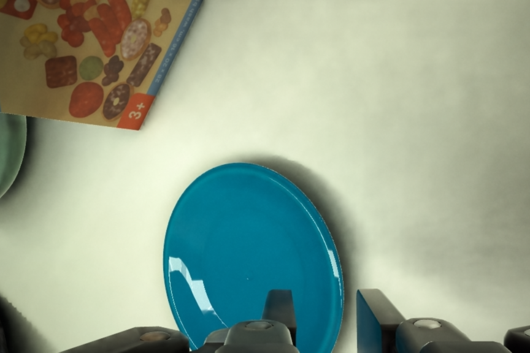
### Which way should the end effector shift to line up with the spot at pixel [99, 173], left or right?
Left

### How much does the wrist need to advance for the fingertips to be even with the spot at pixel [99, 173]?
About 14.7 centimeters

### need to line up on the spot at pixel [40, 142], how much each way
Left 17.5 centimeters and up 6.5 centimeters

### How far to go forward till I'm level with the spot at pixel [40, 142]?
About 18.3 centimeters

